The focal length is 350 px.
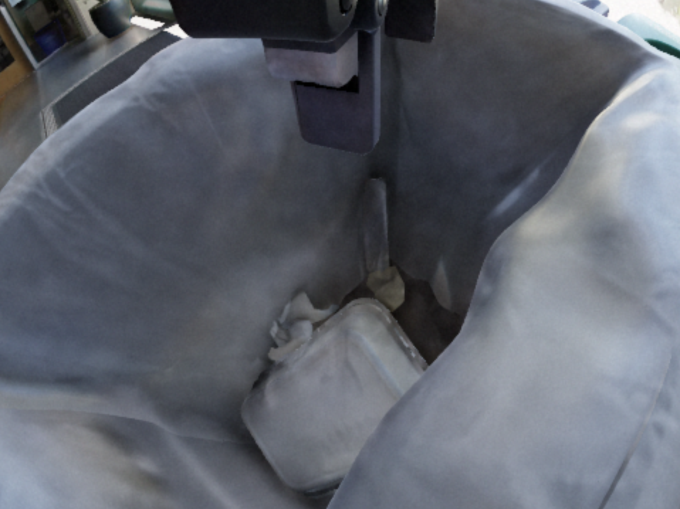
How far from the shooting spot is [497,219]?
26.8 cm

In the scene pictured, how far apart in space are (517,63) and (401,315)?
27.3 cm

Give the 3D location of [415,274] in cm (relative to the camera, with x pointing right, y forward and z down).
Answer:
(8.9, 41.1, 2.4)

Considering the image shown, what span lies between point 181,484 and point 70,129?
0.21 meters

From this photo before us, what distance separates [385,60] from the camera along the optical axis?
26.3 cm

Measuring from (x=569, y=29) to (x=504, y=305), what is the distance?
208 millimetres

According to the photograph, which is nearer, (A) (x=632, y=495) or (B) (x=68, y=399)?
(A) (x=632, y=495)

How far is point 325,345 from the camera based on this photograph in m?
0.32

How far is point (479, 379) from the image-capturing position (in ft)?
0.32

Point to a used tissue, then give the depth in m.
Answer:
(295, 336), 0.369 m

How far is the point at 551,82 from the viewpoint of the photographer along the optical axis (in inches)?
7.52

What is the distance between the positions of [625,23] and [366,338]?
57.2 centimetres

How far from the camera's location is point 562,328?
9.5cm

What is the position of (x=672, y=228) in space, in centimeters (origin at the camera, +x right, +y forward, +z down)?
(11.6, 8.4, -0.7)

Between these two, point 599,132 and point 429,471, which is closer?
point 429,471

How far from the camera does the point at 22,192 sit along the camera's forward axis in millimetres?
121

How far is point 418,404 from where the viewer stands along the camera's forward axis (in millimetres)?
103

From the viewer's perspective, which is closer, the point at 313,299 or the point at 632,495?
the point at 632,495
